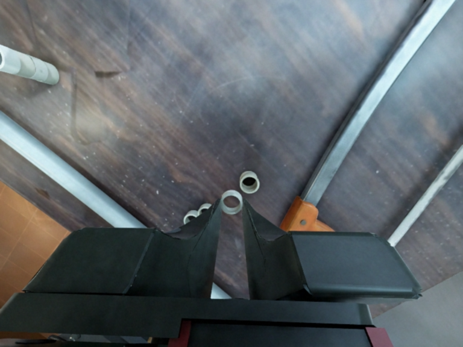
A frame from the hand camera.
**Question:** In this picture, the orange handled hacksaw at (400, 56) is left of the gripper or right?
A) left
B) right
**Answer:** B

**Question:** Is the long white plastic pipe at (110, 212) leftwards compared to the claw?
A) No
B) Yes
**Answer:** B

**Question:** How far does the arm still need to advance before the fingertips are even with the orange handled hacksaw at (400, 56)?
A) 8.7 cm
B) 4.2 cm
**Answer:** A

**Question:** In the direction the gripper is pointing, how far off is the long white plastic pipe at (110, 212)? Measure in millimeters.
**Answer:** 9 mm

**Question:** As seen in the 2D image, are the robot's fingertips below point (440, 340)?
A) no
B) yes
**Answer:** A

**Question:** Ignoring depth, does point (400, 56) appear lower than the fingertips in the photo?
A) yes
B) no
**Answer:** B

